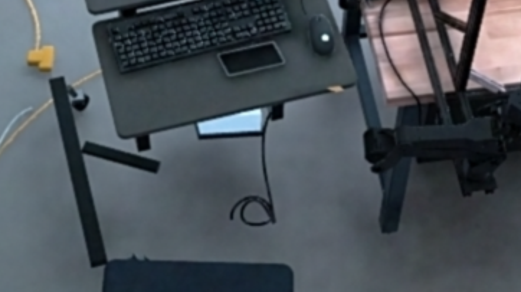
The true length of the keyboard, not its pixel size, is 1.4 ft.
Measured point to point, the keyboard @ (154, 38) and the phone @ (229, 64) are 0.6 ft apart.
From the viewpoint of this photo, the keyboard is 10.5 ft away.
